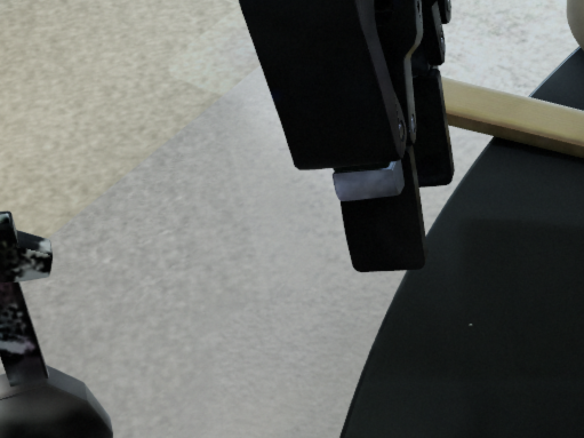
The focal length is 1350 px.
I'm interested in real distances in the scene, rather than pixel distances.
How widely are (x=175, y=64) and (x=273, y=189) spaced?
0.325m

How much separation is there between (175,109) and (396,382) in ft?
4.699

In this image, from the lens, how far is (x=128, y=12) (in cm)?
203.5

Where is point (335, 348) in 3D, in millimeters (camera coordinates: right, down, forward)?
(47, 141, 1476)

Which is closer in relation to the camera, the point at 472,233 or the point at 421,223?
the point at 421,223

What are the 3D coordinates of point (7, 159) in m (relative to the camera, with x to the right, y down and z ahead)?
(-0.373, -0.078, 1.776)

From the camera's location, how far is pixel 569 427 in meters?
0.413

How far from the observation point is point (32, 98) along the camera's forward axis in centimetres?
187.8

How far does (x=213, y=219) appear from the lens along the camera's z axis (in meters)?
1.655

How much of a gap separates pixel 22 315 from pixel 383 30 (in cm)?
22.2

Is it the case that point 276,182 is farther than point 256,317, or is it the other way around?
point 276,182

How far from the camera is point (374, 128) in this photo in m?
0.331

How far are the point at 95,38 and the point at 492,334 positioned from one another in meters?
1.609

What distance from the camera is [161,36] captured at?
6.490 feet

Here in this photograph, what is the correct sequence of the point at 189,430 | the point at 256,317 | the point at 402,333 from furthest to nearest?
1. the point at 256,317
2. the point at 189,430
3. the point at 402,333

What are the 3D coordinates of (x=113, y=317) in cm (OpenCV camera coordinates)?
(-20.2, 11.1, 153.6)

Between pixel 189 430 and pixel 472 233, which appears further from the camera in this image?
pixel 189 430

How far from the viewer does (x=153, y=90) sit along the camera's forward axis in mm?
1873

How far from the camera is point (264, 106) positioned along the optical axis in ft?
5.989

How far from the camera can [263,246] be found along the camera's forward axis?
63.41 inches

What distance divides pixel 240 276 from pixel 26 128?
43.2 centimetres

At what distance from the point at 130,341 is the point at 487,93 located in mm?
1024

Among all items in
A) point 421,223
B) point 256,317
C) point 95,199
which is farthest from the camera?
point 95,199
